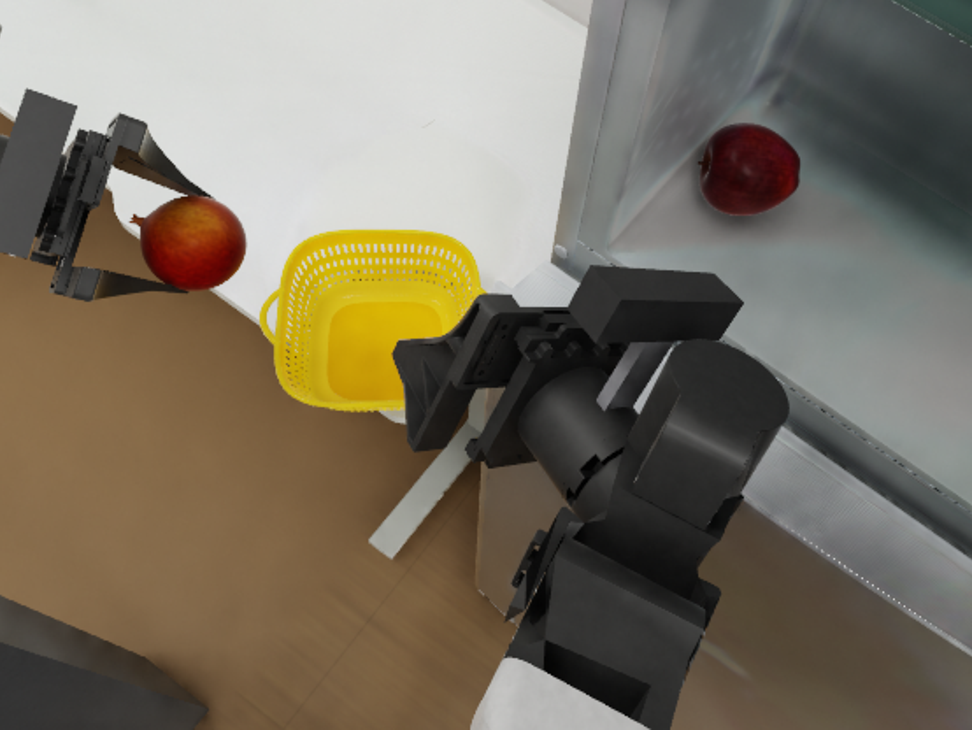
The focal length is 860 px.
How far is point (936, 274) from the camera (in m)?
0.679
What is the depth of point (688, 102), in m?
0.588
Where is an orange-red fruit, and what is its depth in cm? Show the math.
Position in the image: (213, 234)
Endpoints: (175, 198), (211, 287)
Span in pixels = √((211 − 175)² + (287 − 198)²) = 96 px
Physical span ≈ 6.9 cm
Depth = focal length × physical span / span in pixels = 860 × 6.9 / 96 = 61.8 cm
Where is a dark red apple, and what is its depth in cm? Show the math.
Position in the image: (730, 183)
Endpoints: (700, 169), (799, 169)
Span in pixels = 799 − 700 = 99 px
Physical span ≈ 7.5 cm
Depth = focal length × physical span / span in pixels = 860 × 7.5 / 99 = 65.2 cm
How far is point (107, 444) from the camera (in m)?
1.569
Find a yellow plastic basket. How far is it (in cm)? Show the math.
Position in the image: (334, 364)
Endpoints: (299, 399), (418, 230)
Span in pixels = √((418 − 299)² + (399 − 230)²) = 207 px
Physical span ≈ 21.1 cm
Depth = focal length × physical span / span in pixels = 860 × 21.1 / 207 = 87.7 cm
